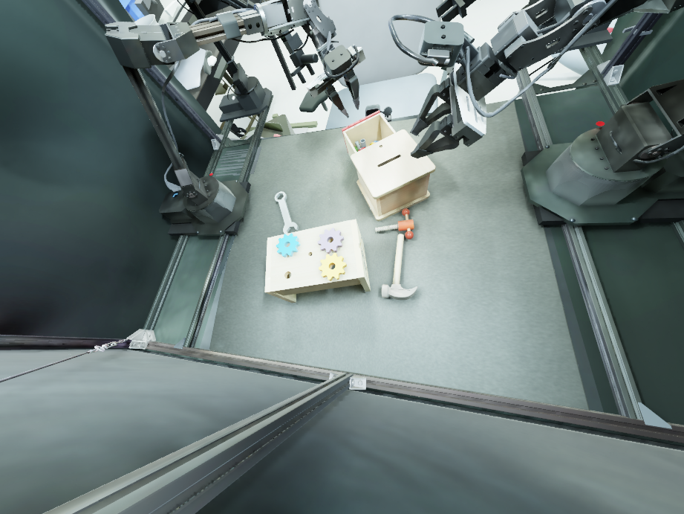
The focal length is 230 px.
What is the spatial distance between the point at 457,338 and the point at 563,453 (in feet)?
0.684

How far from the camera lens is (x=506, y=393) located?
427 mm

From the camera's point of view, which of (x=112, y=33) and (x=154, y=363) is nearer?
(x=112, y=33)

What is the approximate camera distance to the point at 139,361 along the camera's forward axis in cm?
44.9

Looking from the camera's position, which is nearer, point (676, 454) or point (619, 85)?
point (676, 454)

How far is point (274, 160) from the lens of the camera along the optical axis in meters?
0.771

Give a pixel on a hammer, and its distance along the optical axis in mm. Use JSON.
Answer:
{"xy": [404, 293], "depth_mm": 494}

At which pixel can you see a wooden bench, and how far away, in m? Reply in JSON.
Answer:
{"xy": [284, 273], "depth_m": 0.460}

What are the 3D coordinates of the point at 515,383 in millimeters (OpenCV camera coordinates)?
(298, 218, 429)

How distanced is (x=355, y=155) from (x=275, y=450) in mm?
554

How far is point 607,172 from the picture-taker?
1.351 ft

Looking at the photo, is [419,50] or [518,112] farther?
[518,112]

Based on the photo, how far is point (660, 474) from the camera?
25.0 cm

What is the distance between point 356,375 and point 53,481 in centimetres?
41.0

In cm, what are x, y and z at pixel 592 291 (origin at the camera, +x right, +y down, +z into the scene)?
(43.8, 5.8, 43.4)

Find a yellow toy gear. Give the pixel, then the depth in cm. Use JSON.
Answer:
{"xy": [326, 268], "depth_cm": 43.3}

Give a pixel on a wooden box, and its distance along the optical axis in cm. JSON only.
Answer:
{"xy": [399, 186], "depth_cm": 49.5}

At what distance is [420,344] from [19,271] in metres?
0.804

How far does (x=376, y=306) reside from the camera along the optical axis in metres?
0.524

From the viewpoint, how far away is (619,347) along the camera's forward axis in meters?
0.402

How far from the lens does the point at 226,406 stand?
10.46 inches
